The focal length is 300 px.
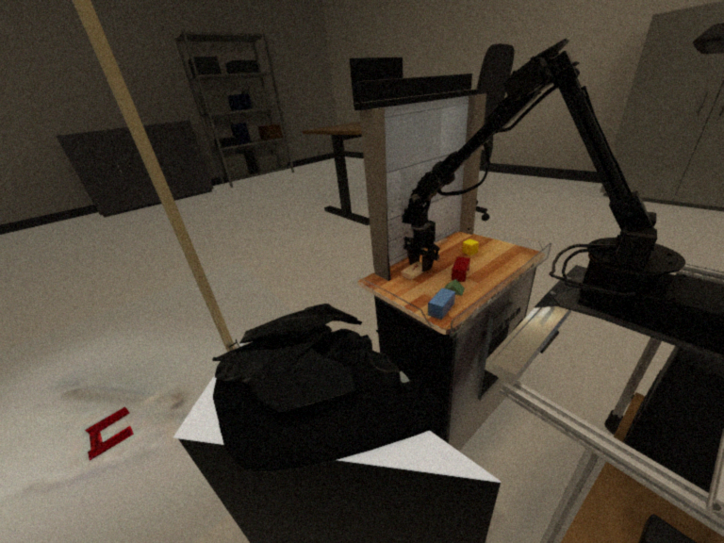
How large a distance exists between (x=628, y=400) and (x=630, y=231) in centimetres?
65.7

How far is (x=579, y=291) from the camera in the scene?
0.500 m

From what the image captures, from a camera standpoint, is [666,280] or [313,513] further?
[313,513]

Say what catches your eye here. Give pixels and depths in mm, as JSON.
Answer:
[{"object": "blue block", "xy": [444, 304], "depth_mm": 547}, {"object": "black jacket", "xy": [343, 389], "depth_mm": 406}]

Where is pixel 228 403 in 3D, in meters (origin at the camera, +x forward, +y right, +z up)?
(0.470, -0.210, -0.207)

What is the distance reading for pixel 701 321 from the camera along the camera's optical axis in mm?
376

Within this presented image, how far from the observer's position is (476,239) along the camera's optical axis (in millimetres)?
833

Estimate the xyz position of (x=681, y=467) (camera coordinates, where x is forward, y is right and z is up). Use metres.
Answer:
(0.571, 0.611, -0.374)

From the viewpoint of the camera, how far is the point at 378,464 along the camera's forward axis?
1.251 feet

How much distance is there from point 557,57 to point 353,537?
2.616 feet

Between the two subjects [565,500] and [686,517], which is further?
[686,517]

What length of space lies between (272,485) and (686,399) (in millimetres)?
718

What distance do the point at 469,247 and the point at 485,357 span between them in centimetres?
27.3

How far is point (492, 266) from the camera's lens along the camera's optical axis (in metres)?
0.704

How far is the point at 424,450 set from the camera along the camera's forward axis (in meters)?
0.391

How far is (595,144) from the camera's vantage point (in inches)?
16.06

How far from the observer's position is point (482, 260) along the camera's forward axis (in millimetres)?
731

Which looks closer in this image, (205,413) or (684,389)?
(205,413)
